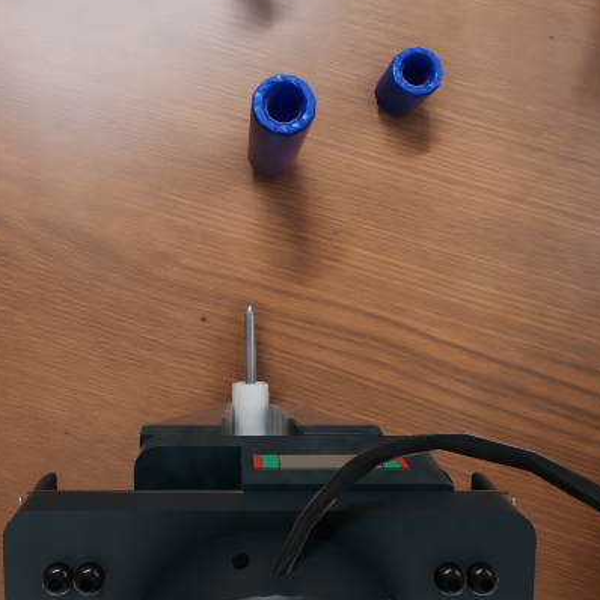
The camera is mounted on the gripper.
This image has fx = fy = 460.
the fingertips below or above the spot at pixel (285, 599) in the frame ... above
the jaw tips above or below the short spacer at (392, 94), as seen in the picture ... below
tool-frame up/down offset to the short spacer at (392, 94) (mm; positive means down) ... -138
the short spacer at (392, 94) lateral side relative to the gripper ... right
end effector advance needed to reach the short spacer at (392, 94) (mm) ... 17
